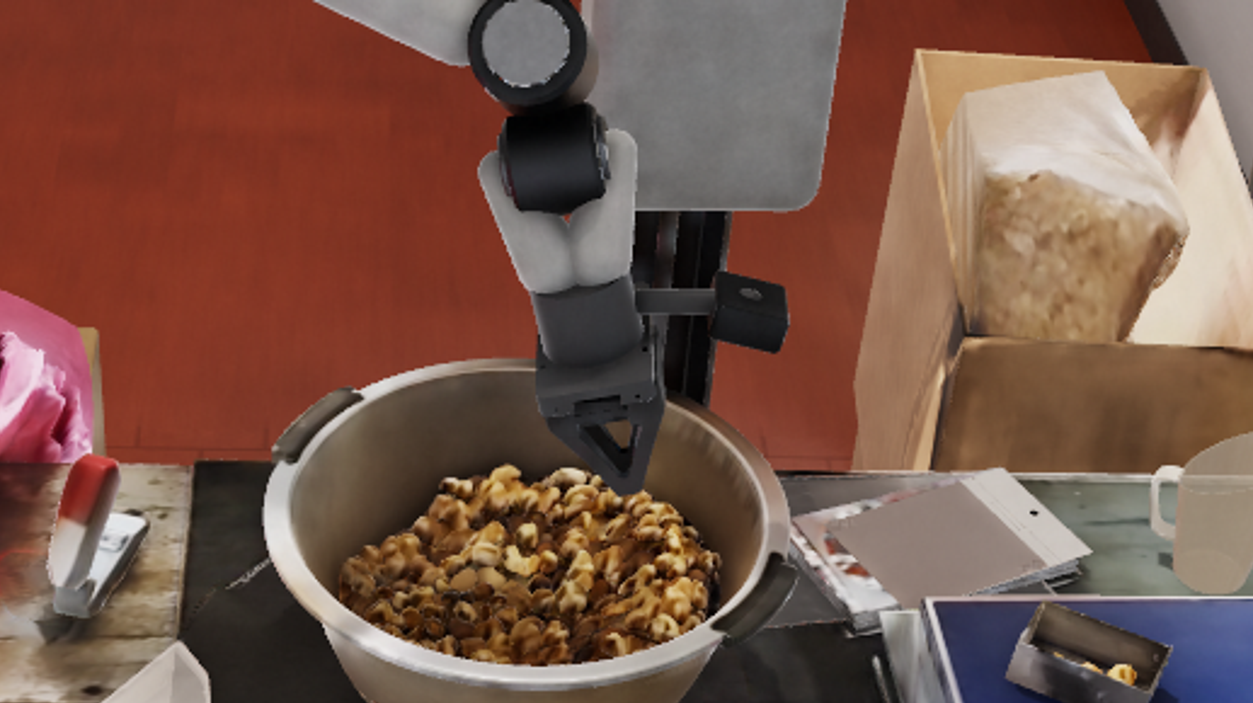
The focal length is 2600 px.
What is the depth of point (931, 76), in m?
2.412
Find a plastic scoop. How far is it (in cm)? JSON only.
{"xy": [1229, 500], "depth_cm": 165.4}
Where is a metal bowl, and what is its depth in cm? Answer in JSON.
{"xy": [357, 444], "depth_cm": 157.5}
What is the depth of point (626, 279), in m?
1.416
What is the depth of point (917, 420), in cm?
223.5
